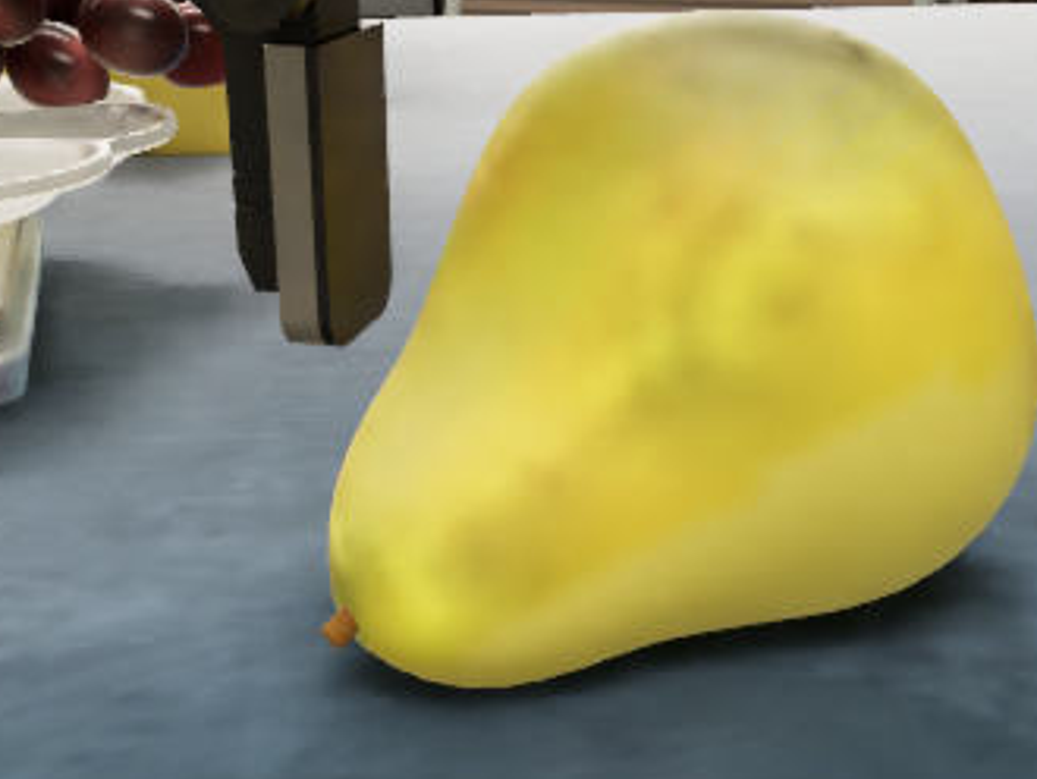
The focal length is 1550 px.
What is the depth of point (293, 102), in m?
0.179
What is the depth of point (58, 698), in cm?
17.6
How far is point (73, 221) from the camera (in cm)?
38.4
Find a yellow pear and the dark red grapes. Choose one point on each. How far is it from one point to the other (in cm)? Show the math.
Yellow pear: at (611, 340), depth ≈ 16.3 cm
Dark red grapes: at (32, 10), depth ≈ 29.7 cm
Difference across the image ≈ 11.9 cm
Depth difference = 29.7 - 16.3 = 13.4 cm
Total distance = √(difference across the image² + depth difference²) = √(11.9² + 13.4²) = 17.9 cm
